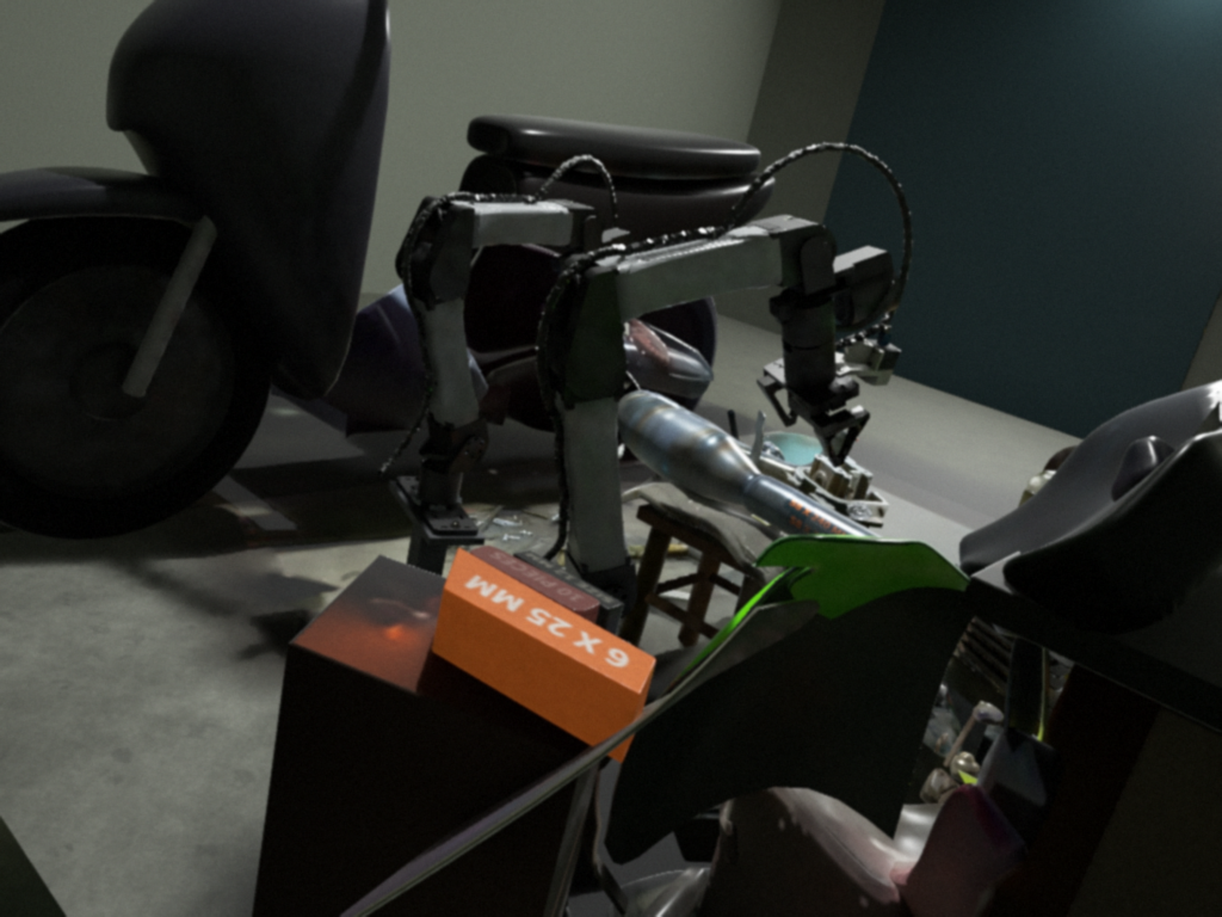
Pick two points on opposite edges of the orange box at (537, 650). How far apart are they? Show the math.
Real span ≈ 6.5 cm
Edges: (511, 698), (563, 607)
Span in pixels = √((563 − 511)² + (698 − 607)²) = 105 px
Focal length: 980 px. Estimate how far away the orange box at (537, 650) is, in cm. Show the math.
Depth = focal length × real span / span in pixels = 980 × 6.5 / 105 = 60.7 cm
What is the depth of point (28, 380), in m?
1.33
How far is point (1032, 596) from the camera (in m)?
0.58
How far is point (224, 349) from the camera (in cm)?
152.4
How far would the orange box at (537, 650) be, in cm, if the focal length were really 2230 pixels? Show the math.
Depth = focal length × real span / span in pixels = 2230 × 6.5 / 105 = 138.0 cm
